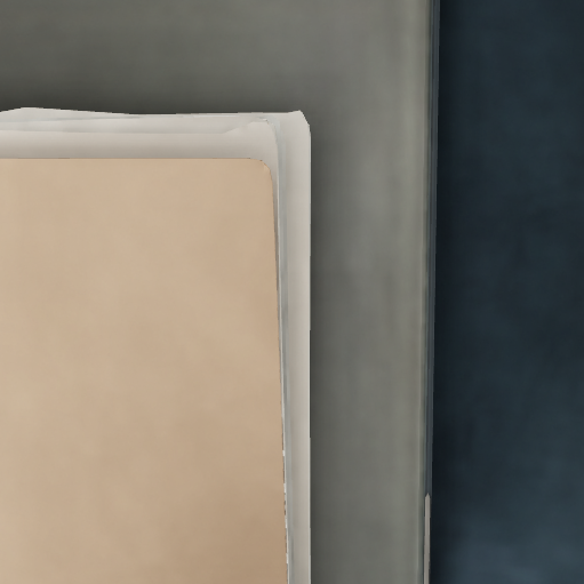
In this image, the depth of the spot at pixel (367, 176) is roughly 16 centimetres.
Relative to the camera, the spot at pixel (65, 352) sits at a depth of 13 centimetres.
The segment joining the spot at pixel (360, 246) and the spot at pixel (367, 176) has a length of 1 centimetre.
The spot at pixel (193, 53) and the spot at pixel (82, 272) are 4 centimetres apart.
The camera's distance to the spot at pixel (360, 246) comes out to 16 centimetres.
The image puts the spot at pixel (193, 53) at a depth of 16 centimetres.
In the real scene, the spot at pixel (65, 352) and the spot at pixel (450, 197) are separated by 7 centimetres, point to point.
